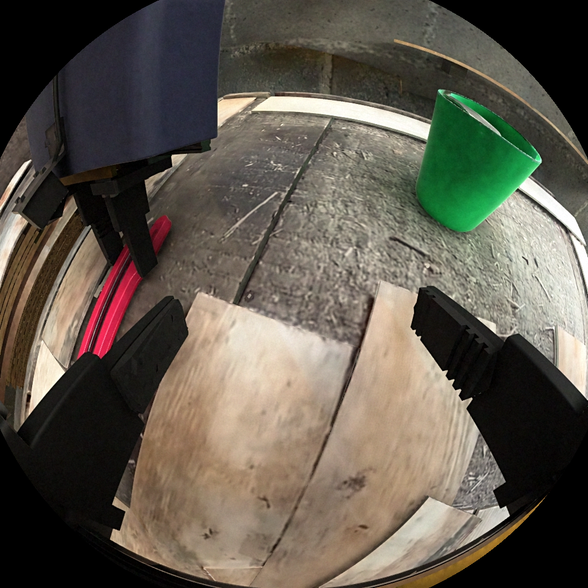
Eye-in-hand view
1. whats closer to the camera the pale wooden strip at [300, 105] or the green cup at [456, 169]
the green cup
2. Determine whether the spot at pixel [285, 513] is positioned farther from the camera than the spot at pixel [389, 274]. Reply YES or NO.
NO
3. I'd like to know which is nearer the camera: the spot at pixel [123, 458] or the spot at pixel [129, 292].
the spot at pixel [123, 458]
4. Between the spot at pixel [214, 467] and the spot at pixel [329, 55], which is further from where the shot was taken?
the spot at pixel [329, 55]
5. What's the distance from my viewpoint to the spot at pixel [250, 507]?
75 mm
